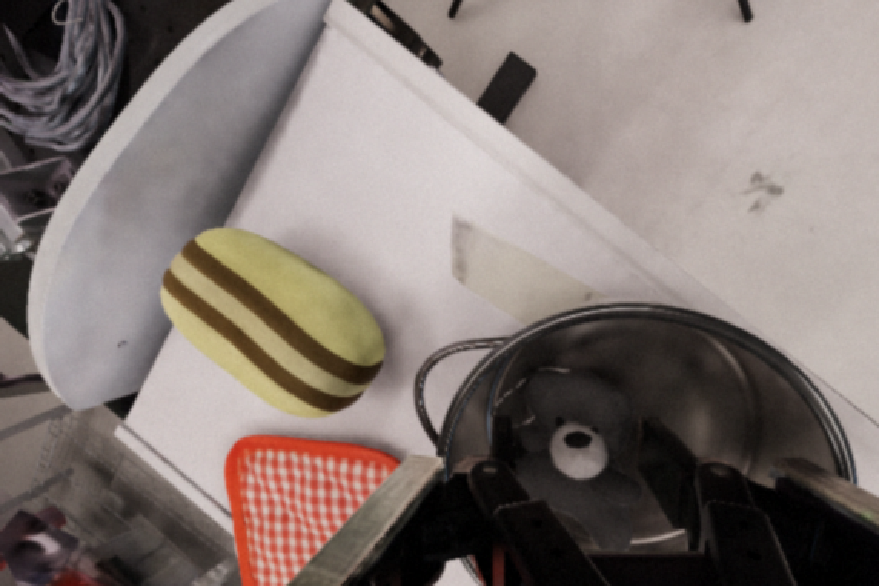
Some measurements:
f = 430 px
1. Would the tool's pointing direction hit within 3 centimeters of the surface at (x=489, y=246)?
nope
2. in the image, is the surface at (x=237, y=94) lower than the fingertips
nope
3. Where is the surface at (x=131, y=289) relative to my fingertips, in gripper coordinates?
0.200 meters to the left, 0.050 meters up and 0.048 meters forward
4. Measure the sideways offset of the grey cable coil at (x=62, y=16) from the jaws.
0.334 meters to the left
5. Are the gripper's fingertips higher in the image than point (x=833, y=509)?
yep
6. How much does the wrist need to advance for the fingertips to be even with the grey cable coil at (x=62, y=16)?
~0.192 meters
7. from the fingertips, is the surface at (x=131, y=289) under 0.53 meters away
yep
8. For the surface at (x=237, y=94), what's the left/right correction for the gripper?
0.132 meters to the left
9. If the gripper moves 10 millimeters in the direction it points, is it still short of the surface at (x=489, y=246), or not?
yep
